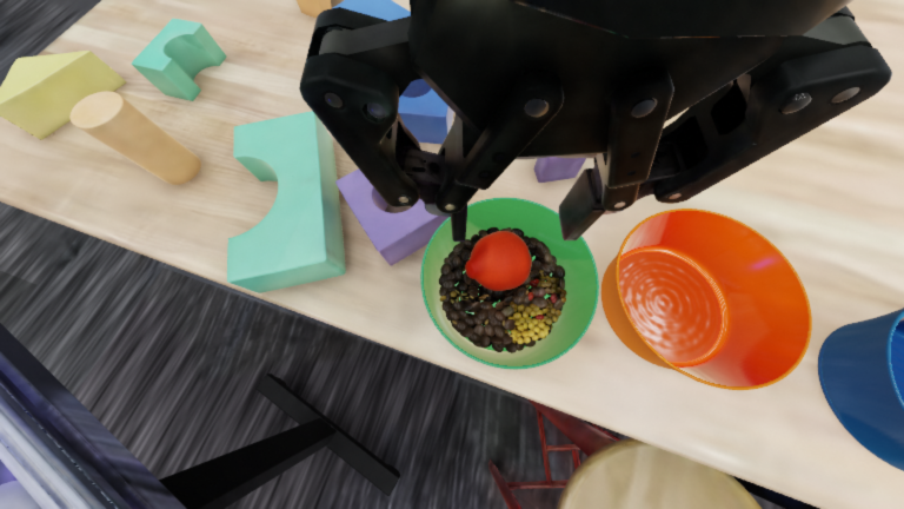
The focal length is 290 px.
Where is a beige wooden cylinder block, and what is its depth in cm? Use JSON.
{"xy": [151, 139], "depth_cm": 25.0}
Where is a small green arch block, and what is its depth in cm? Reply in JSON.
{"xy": [188, 47], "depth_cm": 32.7}
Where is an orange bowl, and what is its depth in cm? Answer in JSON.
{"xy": [755, 332], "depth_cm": 20.7}
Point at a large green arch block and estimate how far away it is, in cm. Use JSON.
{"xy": [312, 245], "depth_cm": 22.4}
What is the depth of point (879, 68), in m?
0.066
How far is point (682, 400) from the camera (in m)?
0.215
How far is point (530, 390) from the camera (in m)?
0.219
